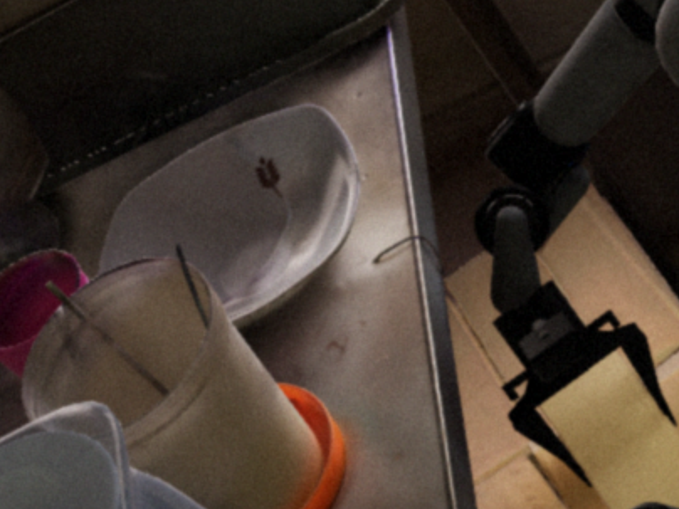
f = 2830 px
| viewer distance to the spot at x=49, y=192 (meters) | 2.15 |
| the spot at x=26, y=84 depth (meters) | 2.11 |
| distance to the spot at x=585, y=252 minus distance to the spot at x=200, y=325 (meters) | 0.63 |
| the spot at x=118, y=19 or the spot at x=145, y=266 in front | spot at x=145, y=266 |
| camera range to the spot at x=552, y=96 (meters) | 2.13 |
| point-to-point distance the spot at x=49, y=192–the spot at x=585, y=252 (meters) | 0.51 |
